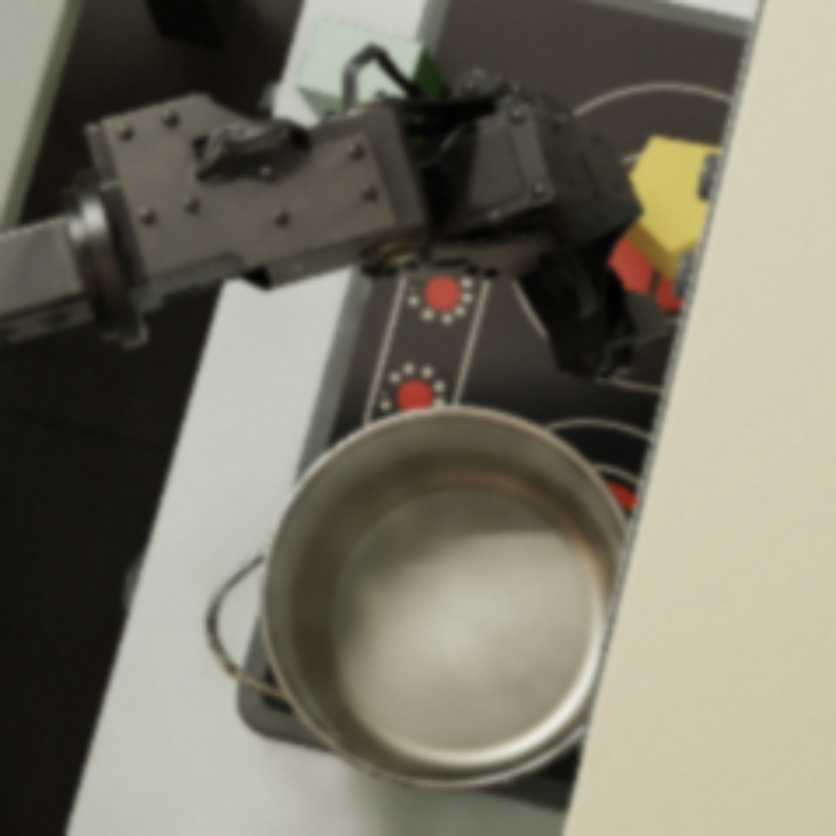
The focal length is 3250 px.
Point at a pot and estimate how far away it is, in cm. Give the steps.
Location: (508, 564)
Opposite edges: (333, 751), (563, 441)
Size in pixels = sqrt((563 - 333)**2 + (751 - 441)**2) = 386 px
Physical size ~ 12.0 cm
Depth = focal length * physical size / size in pixels = 3250 * 12.0 / 386 = 101.0 cm
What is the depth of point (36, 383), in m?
1.662
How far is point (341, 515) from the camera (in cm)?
107.0
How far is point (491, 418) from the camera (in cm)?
102.9
